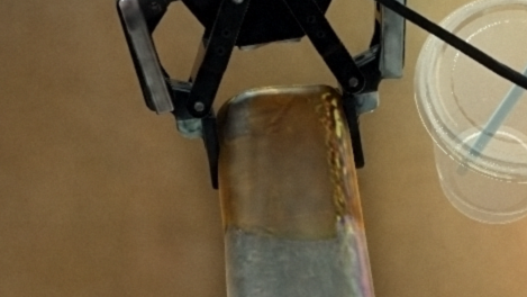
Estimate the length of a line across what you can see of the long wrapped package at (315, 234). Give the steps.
Physical size ≈ 6.7 cm
Edge pixels: (224, 241), (365, 231)
Size in pixels = √((365 - 224)² + (241 - 231)²) = 141 px
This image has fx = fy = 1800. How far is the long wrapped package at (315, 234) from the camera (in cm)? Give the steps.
Distance = focal length × physical size / size in pixels = 1800 × 6.7 / 141 = 85.5 cm
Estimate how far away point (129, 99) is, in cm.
93.3
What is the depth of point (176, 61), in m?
0.944
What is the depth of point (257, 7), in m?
0.860
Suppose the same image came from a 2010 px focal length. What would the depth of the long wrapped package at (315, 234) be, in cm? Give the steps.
Distance = focal length × physical size / size in pixels = 2010 × 6.7 / 141 = 95.5 cm
